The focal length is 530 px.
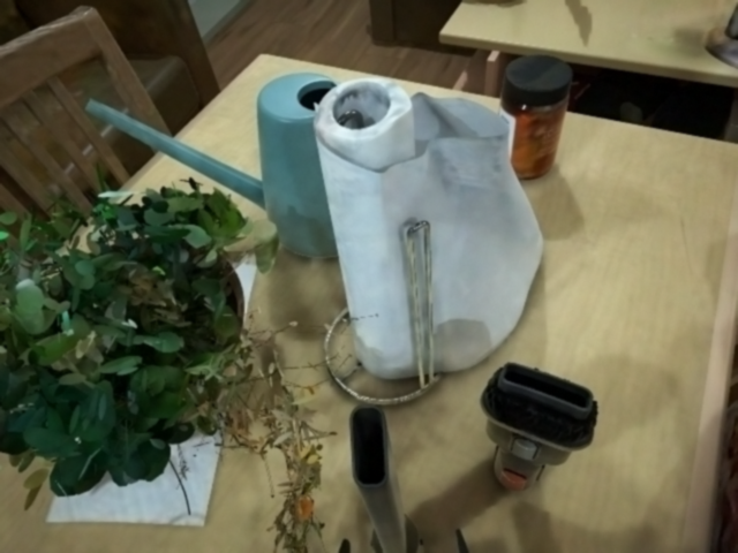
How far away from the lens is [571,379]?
49.7cm

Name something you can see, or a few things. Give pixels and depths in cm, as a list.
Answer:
- crevice nozzle (376, 444): 27.2 cm
- green plant (167, 316): 34.4 cm
- wire towel holder (421, 225): 31.8 cm

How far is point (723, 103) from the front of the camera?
4.963 ft

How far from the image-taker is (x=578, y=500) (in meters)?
0.43

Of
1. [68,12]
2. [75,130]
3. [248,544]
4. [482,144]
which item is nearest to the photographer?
[482,144]

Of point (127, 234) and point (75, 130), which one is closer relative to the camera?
point (127, 234)

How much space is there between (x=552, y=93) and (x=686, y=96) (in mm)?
1262

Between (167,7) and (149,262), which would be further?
(167,7)

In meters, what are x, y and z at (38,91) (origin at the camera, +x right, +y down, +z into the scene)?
(-0.930, -0.521, 1.503)

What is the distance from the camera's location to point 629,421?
1.537 feet

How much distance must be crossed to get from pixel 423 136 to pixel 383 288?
0.392 ft

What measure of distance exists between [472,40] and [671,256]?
3.717 feet

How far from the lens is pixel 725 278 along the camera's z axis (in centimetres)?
54.7

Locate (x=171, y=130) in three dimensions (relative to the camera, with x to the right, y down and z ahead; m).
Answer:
(-0.560, -0.413, 1.512)

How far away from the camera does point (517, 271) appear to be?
0.51 meters

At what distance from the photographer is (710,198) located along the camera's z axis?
0.61 m

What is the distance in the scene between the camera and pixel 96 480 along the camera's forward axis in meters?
0.27

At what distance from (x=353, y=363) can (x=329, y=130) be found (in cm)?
28.3
